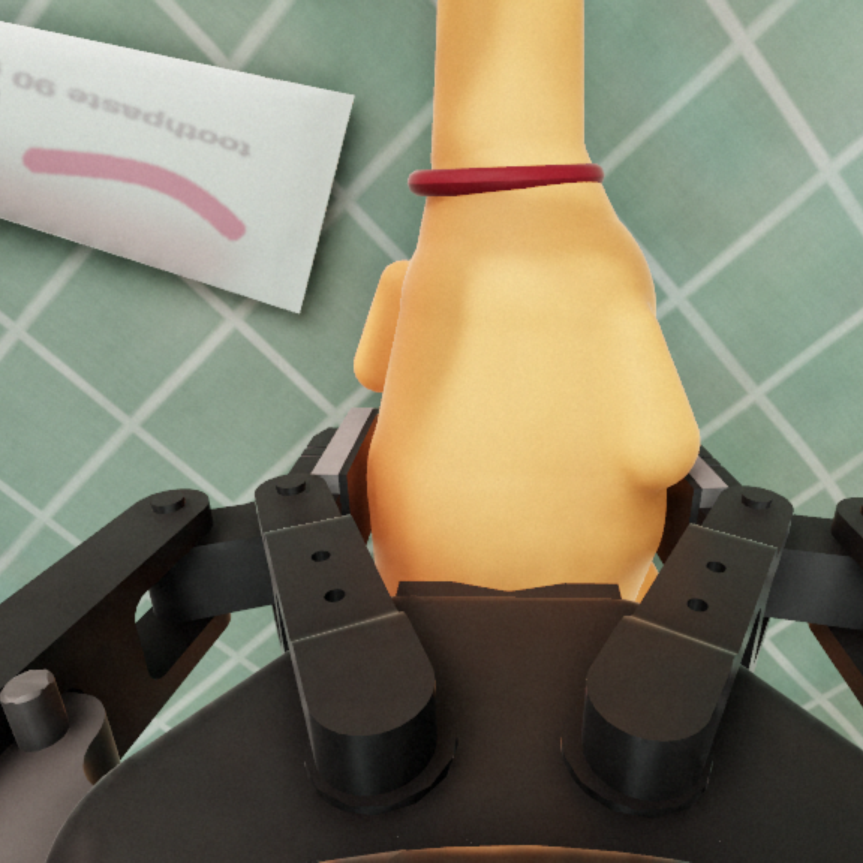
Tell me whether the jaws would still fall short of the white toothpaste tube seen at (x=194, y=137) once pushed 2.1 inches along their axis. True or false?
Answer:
False
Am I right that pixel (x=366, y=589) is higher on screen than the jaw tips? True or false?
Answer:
False
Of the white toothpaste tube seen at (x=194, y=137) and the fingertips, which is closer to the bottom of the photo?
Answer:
The fingertips
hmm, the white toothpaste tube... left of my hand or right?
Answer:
Left
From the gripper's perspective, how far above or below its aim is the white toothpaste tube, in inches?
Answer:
Up by 2.7 inches
